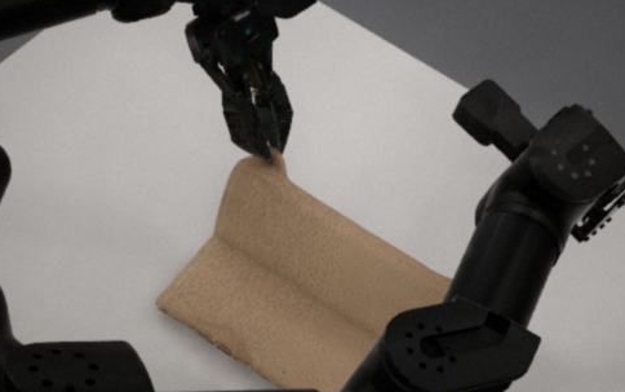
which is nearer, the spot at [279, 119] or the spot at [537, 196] spot at [537, 196]
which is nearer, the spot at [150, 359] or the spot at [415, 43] spot at [150, 359]
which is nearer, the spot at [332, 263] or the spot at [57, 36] spot at [332, 263]
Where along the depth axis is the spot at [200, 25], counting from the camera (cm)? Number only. 227
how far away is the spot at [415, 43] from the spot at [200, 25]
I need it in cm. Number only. 151
